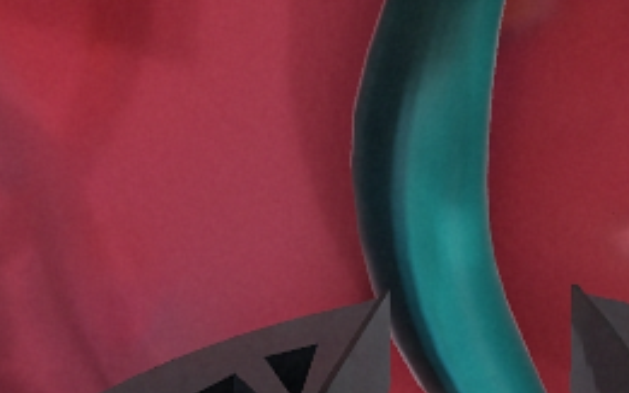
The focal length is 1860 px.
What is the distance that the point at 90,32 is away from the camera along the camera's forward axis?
0.20 m

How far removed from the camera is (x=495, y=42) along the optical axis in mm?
191

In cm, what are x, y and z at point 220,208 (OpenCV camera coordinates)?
(-1.0, 0.1, 21.1)

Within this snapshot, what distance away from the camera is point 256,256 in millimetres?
215

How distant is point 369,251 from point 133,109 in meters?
0.03

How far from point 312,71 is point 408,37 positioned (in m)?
0.02

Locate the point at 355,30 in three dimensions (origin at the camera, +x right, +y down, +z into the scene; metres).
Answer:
(0.004, -0.018, 0.203)

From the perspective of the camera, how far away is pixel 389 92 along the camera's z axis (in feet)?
0.63

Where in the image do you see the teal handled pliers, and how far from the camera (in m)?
(444, 295), 0.200 m

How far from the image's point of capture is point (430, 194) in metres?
0.19

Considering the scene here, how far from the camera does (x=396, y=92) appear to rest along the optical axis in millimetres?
191

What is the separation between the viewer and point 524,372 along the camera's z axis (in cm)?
20.8

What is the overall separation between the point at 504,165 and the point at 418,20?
31 mm

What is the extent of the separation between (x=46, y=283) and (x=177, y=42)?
0.03 meters

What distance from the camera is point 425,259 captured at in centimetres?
19.7
